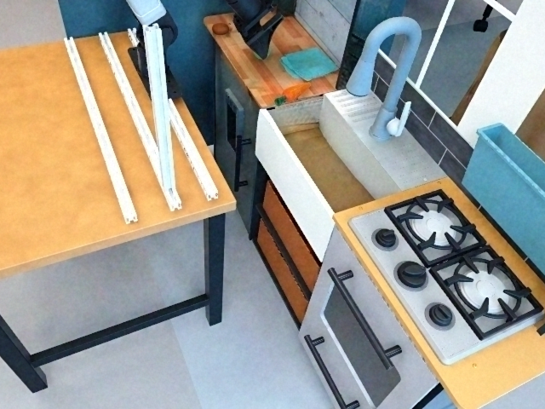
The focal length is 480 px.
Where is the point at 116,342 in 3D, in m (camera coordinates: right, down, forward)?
(-0.404, 0.355, 1.231)

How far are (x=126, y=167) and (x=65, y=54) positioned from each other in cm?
40.3

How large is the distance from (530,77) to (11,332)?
1.054 metres

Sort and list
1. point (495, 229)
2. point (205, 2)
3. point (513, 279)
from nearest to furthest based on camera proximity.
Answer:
point (513, 279), point (495, 229), point (205, 2)

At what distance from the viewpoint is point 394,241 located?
0.830m

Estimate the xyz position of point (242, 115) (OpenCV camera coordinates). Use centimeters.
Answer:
(-7.7, -22.6, 120.8)

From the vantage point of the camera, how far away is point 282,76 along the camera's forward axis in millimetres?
1140

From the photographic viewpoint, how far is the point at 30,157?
907 millimetres

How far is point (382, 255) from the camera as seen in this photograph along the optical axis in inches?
32.32

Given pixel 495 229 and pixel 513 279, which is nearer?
pixel 513 279

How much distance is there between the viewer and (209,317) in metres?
1.250

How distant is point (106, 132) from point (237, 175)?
412 millimetres

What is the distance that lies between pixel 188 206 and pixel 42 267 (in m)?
0.710

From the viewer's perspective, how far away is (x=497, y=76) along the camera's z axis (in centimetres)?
80.2

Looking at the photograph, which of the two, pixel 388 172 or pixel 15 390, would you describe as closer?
pixel 388 172

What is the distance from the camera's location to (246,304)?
133.4 cm

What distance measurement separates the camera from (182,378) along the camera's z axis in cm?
118.8
